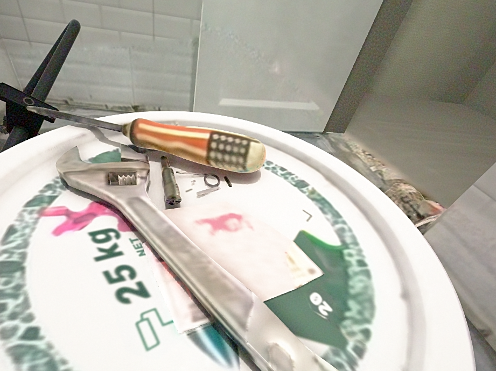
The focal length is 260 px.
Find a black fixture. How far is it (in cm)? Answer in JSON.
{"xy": [16, 121], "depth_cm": 37.8}
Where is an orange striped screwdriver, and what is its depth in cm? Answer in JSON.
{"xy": [249, 149], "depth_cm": 20.2}
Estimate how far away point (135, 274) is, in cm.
14.7
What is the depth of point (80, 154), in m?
0.213
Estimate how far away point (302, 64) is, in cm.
88.6
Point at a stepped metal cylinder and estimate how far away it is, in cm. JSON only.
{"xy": [169, 187], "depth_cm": 18.9}
